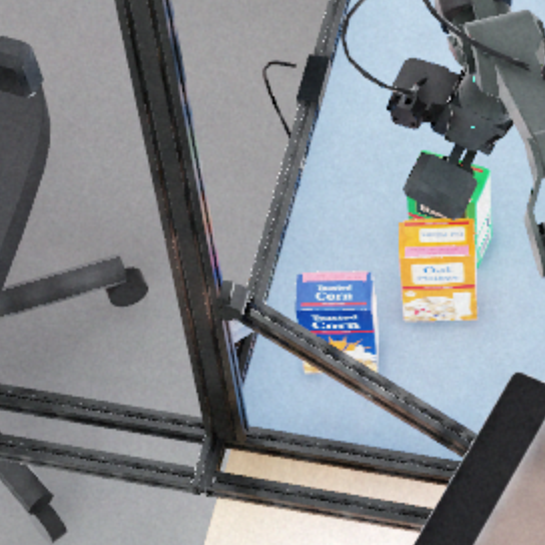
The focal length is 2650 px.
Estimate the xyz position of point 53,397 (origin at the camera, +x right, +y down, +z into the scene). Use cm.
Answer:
(-21.9, 12.5, 264.9)

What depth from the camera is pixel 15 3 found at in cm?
393.2

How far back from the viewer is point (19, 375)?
3.577 meters

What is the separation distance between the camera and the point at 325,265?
2.728 meters

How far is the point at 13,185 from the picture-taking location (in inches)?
124.27

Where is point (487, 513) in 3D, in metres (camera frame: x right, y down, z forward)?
(0.144, 0.161, 1.783)

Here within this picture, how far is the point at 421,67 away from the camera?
2527 mm

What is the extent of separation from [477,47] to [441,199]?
0.208m

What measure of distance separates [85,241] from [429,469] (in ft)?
3.983

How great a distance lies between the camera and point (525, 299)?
2685 mm

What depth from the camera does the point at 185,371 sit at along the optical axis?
3558 mm

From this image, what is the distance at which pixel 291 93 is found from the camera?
3.798 meters

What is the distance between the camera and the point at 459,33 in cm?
234.2

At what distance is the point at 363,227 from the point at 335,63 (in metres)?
0.218

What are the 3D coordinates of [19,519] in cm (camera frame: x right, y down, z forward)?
(-32.9, 32.1, 345.7)
